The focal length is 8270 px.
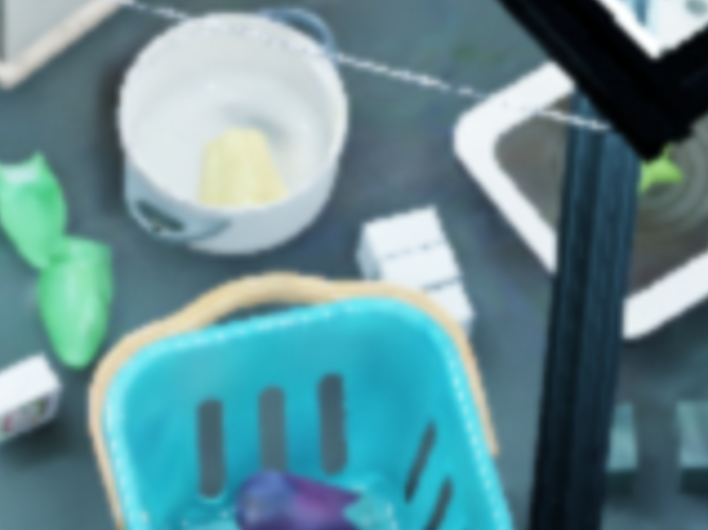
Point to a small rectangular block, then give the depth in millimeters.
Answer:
(696, 478), 4107 millimeters

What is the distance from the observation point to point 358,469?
13.485 feet

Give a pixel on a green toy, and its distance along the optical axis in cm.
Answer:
(20,189), 418.8 cm

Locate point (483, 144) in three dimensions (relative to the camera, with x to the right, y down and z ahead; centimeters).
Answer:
(6.5, -6.1, 417.6)

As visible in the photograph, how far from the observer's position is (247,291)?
402.8 cm

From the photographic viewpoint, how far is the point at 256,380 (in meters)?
4.038

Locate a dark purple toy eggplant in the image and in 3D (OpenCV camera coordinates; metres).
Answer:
[296,505], at (-0.028, 0.118, 4.069)

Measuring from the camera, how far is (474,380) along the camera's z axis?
400.7cm

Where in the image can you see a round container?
(175, 86)

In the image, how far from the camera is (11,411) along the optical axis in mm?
4096

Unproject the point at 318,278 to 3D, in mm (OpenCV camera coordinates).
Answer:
(-18, 7, 4174)

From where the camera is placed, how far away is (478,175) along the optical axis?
4167 millimetres

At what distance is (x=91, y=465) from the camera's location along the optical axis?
4.118 m

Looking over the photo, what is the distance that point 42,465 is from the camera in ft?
13.506
